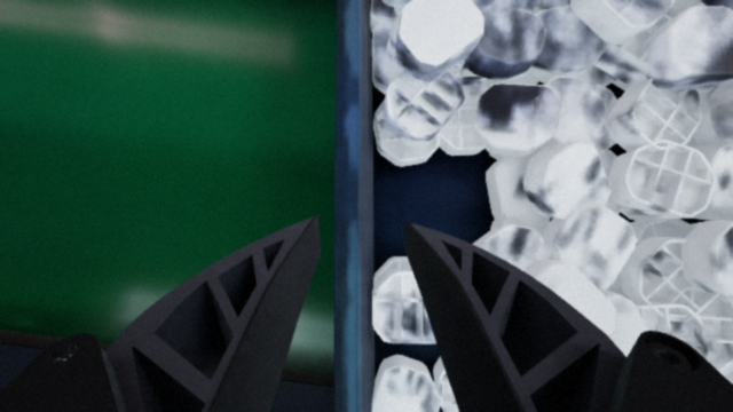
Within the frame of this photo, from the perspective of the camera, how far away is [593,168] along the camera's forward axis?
180 mm

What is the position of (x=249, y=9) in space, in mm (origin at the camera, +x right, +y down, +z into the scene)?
(-86, -144, 235)

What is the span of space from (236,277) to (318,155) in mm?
162

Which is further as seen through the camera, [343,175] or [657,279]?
[657,279]

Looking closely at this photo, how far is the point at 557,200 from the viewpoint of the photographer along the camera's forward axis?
0.18 m

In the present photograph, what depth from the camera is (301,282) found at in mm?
90

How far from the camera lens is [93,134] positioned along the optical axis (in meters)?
0.23

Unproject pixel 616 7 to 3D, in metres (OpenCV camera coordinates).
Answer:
(0.138, -0.110, 0.178)

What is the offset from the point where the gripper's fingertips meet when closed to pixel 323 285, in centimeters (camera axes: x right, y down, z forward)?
(-2.9, 4.6, 11.8)

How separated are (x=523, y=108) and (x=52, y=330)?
34.3 centimetres

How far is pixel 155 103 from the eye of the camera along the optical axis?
0.23 meters

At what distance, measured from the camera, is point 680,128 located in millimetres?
191

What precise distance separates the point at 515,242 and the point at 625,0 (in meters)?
0.15

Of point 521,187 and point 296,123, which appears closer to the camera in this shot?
point 521,187

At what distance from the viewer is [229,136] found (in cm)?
23.0

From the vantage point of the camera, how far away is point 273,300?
0.07 meters

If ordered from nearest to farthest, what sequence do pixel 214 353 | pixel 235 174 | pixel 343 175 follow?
pixel 214 353, pixel 343 175, pixel 235 174

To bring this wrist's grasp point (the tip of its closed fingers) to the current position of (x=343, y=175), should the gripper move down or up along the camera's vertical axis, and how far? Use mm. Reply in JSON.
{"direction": "up", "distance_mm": 24}

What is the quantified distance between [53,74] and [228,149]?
5.49 inches

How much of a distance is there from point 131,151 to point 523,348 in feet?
0.88

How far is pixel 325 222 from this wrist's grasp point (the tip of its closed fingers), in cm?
12.3

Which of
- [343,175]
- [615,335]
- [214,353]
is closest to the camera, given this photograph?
[214,353]

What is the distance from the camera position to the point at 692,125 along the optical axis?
18.7 cm

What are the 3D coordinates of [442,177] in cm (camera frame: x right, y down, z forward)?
(5.2, -1.9, 21.8)

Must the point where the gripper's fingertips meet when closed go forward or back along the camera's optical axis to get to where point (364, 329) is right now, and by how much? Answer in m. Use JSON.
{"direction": "forward", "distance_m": 0.064}

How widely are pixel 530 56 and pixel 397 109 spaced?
8.0cm
